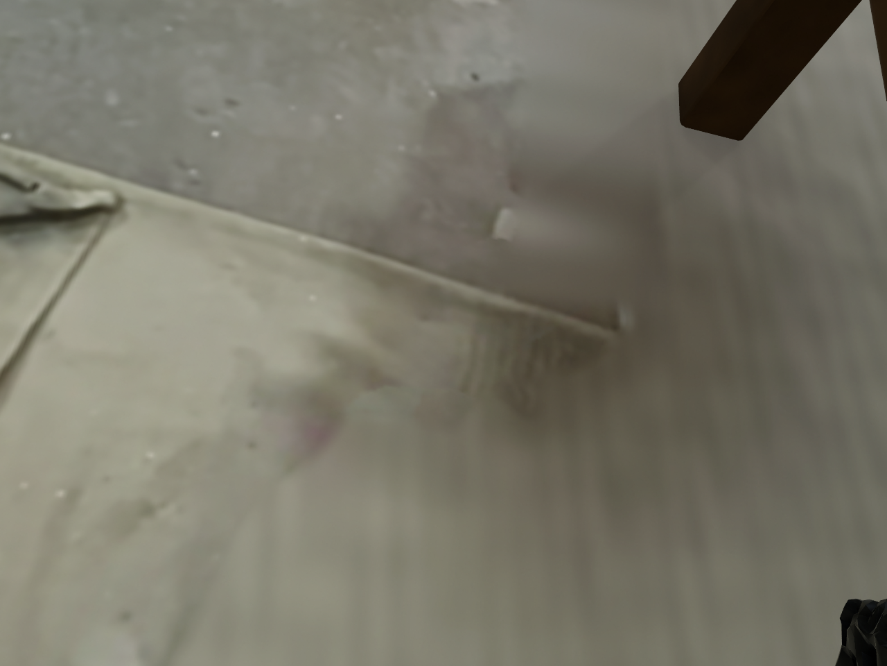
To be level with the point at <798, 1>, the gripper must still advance 15.9 inches.
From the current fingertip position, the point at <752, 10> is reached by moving 6.1 inches right, 0.3 inches up and 16.6 inches forward.
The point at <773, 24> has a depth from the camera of 18.2 inches.
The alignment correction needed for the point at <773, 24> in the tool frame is 6.4 inches right and 0.1 inches up.
